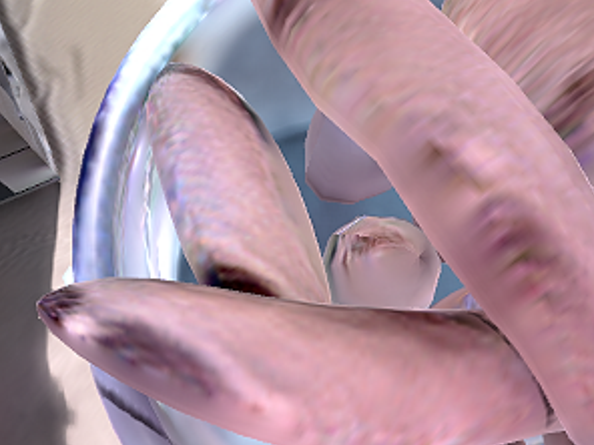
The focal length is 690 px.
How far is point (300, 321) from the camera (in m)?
0.146
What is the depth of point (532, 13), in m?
0.165
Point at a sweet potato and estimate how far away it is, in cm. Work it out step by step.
Pixel: (364, 409)
Edges: (76, 353), (547, 398)
Apparent size = √((547 − 76)² + (398 − 353)²) = 473 px
Actual size ≈ 9.9 cm
Distance from the camera = focal length × actual size ÷ apparent size = 690 × 9.9 ÷ 473 = 14.4 cm
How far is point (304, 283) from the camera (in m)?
0.162
